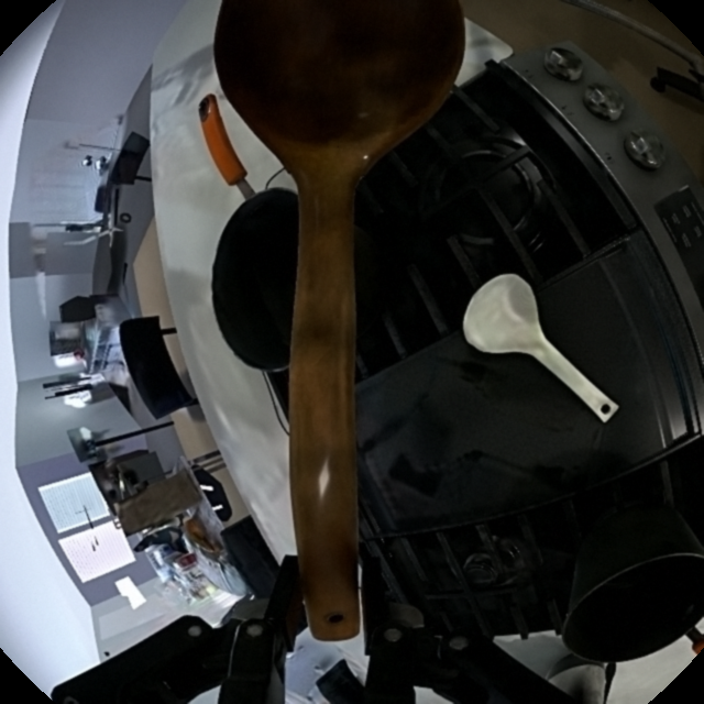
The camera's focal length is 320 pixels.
Fingers closer to the stovetop at (524, 95) or the pot at (631, 540)? the pot
Fingers closer to the white ladle at (495, 327) or the range knob at (648, 160)? the white ladle
